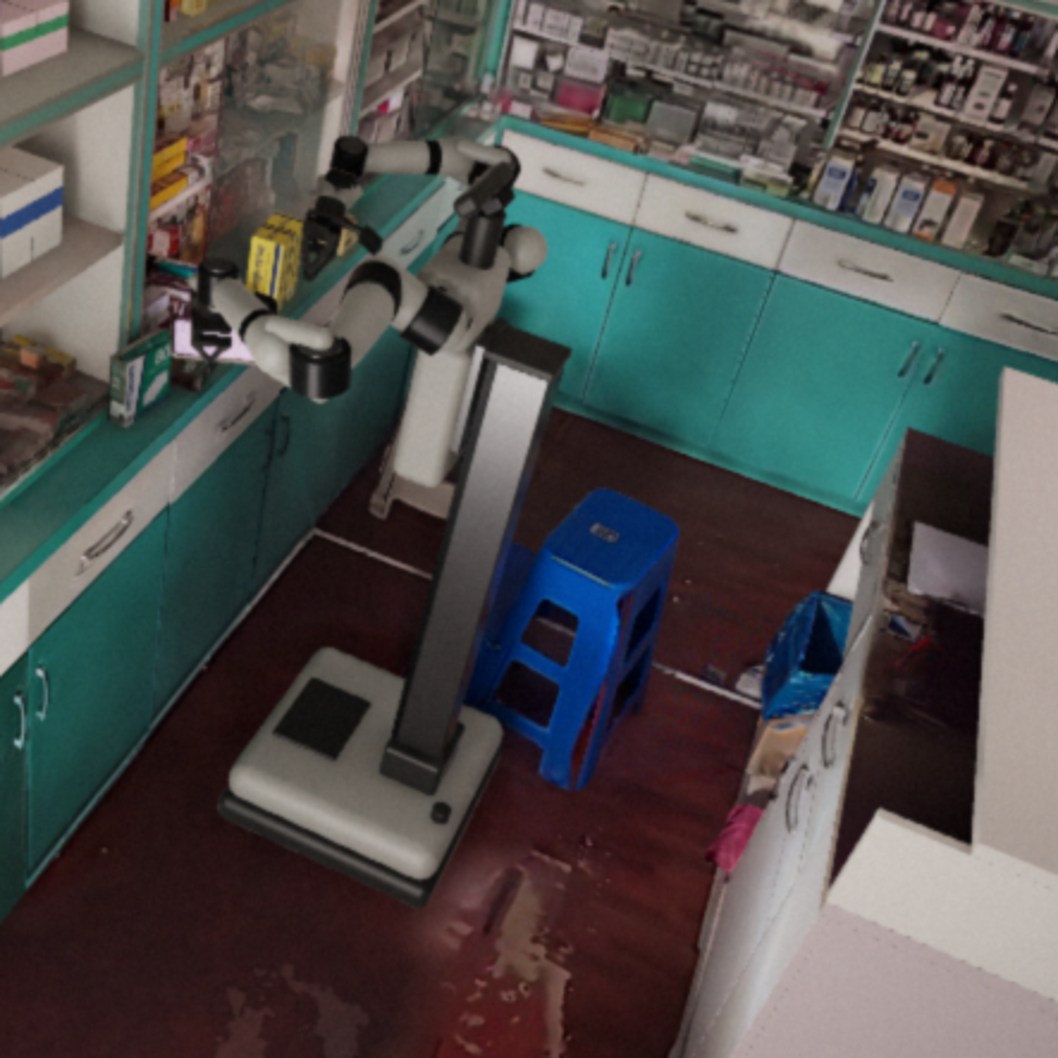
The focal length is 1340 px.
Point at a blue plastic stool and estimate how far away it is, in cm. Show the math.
Pixel: (581, 567)
Opposite edges: (540, 747), (617, 492)
Size in pixels = √((617 - 540)² + (747 - 492)²) = 266 px
Real size ≈ 62.0 cm
Depth = focal length × real size / size in pixels = 1340 × 62.0 / 266 = 312.3 cm
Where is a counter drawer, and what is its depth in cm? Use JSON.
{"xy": [5, 638], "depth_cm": 214.0}
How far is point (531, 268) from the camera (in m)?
2.291
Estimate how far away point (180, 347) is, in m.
2.292
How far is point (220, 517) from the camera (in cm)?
292.7
